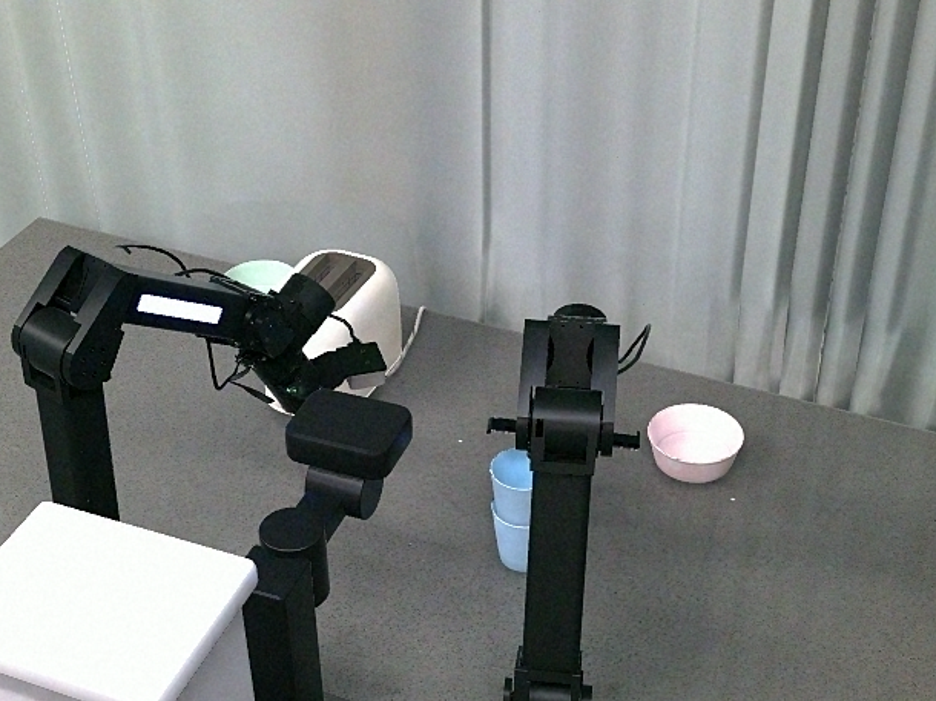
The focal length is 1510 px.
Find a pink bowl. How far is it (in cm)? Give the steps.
Pixel: (694, 445)
Edge pixels: (650, 443), (742, 443)
Apparent size = 742 - 650 = 92 px
Physical size ~ 11.8 cm
Depth = focal length * physical size / apparent size = 1510 * 11.8 / 92 = 193.7 cm
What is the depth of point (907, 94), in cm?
180.5
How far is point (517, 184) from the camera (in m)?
2.14
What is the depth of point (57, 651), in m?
1.03
